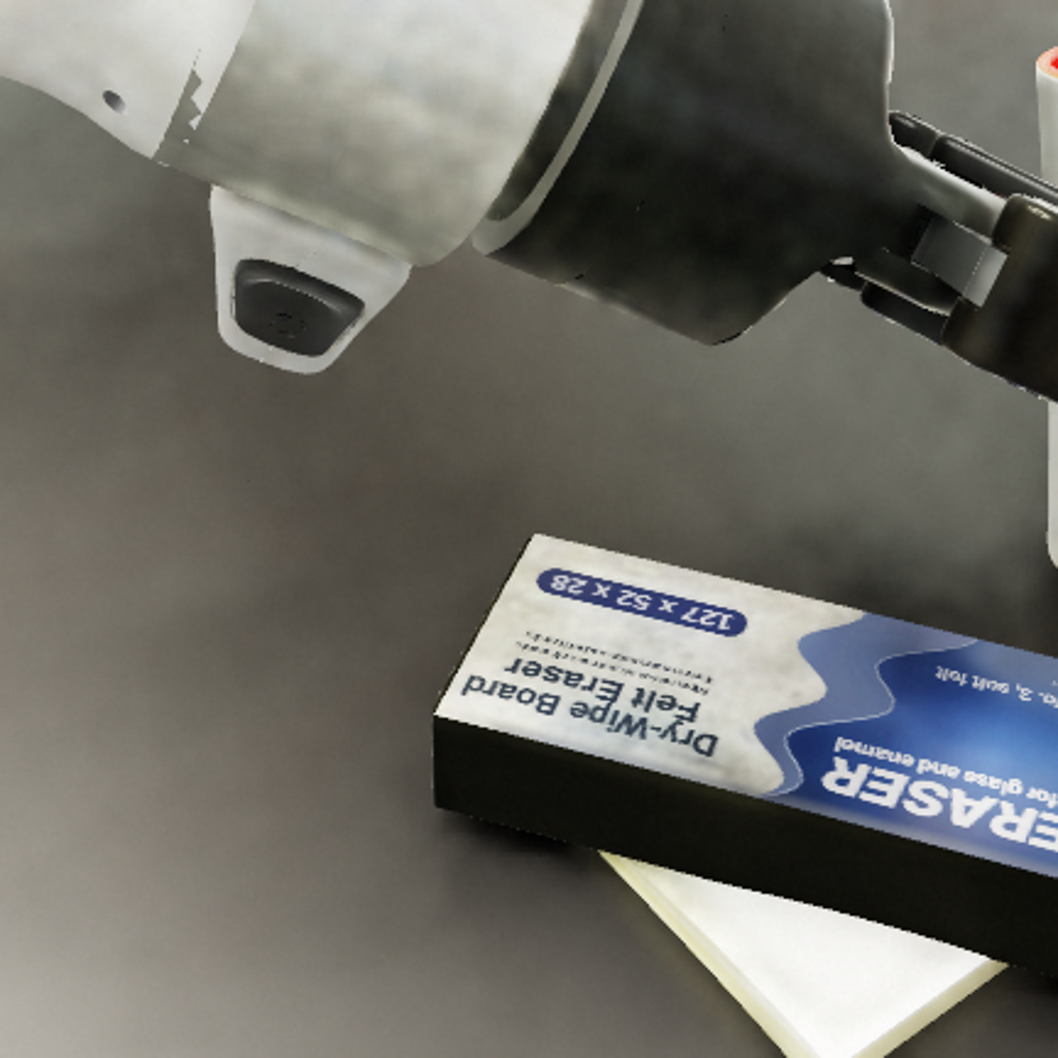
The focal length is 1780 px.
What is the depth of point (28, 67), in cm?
27.0
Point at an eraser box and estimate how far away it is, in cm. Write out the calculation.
Pixel: (1017, 797)
Edge pixels: (760, 893), (839, 604)
Size in pixels = √((839 − 760)² + (893 − 604)²) = 300 px
True size ≈ 5.7 cm
Depth = focal length × true size ÷ size in pixels = 1780 × 5.7 ÷ 300 = 33.8 cm
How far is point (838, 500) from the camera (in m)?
0.426
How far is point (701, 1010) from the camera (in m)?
0.320
